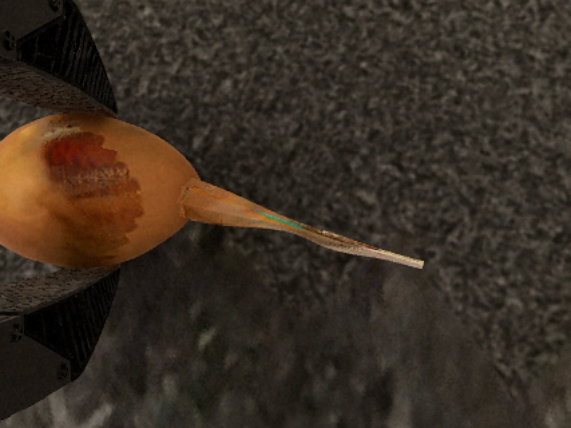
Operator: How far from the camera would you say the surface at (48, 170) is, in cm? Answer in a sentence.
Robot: The surface at (48, 170) sits about 15.9 cm away.
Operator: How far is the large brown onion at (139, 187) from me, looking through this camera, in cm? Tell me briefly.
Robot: 16.3 cm, roughly.
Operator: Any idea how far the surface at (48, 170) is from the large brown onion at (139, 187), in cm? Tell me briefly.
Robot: roughly 2.8 cm
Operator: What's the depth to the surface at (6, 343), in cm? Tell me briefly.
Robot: Somewhere near 11.9 cm.
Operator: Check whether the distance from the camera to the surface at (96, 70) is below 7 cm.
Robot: no
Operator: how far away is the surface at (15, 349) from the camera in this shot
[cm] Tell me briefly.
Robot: 12.2 cm from the camera.
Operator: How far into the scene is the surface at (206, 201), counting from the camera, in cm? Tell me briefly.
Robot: Approximately 16.8 cm.
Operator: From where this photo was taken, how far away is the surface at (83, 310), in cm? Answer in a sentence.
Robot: The surface at (83, 310) sits about 15.4 cm away.
